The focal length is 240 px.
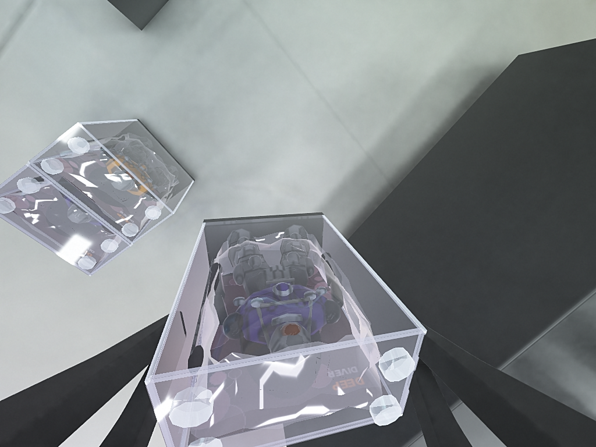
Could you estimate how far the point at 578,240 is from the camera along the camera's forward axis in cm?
16.0

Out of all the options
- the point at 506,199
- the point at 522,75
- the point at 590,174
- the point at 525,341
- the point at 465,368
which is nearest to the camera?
the point at 465,368

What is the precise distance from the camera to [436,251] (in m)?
0.23

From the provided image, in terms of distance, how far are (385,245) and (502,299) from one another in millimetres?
123

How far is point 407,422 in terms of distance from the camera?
0.574 feet

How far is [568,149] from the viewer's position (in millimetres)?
195

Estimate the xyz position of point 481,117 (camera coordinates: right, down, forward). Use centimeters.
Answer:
(21.3, -12.3, 28.1)

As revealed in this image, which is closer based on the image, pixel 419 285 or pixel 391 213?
pixel 419 285

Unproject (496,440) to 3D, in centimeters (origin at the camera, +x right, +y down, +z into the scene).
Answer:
(16.7, 18.3, 20.4)

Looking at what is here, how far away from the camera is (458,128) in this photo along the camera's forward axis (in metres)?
0.30

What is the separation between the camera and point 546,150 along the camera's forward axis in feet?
0.68

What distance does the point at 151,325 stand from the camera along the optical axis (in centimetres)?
8.5

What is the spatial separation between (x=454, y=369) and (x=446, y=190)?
0.788 ft

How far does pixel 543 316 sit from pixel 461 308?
0.05 meters

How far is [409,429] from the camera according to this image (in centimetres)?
17.2

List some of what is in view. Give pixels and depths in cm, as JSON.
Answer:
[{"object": "case", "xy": [307, 361], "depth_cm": 7.3}]

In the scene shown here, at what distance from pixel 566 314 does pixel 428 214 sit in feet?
0.44

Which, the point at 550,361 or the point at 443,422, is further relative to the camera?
the point at 550,361
